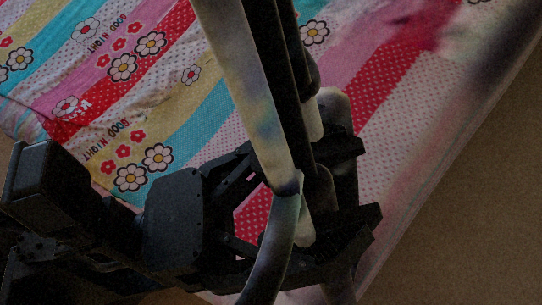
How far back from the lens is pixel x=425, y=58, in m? 1.18 metres
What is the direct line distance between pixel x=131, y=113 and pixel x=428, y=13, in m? 0.80 metres
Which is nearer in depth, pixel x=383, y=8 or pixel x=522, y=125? pixel x=383, y=8
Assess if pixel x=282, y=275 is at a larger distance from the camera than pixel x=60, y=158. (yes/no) no
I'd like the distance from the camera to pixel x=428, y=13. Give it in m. 1.23 metres
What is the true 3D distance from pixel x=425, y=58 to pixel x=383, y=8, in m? 0.19 metres
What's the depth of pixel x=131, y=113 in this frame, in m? 1.29 metres
